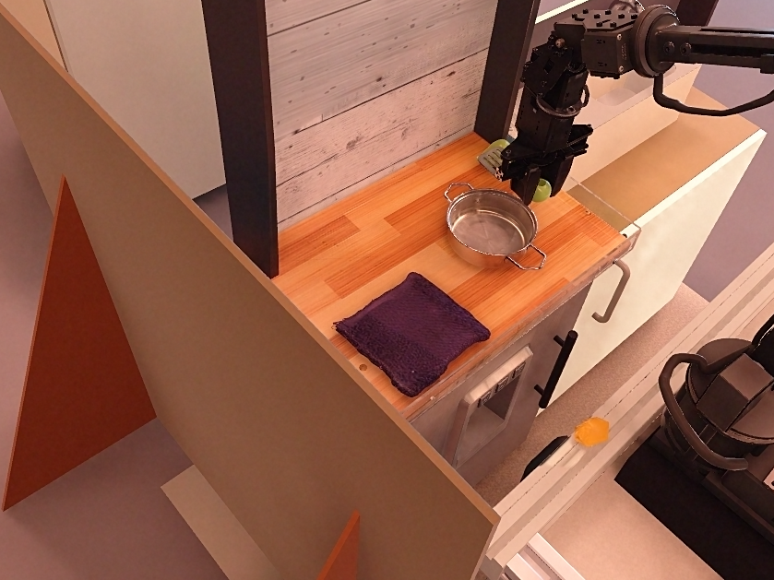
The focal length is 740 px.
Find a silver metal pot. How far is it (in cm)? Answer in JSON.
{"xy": [496, 236], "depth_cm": 79.8}
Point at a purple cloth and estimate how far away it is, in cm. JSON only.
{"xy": [399, 335], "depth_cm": 68.4}
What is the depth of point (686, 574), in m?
0.640
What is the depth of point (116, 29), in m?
1.091
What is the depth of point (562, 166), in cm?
68.2
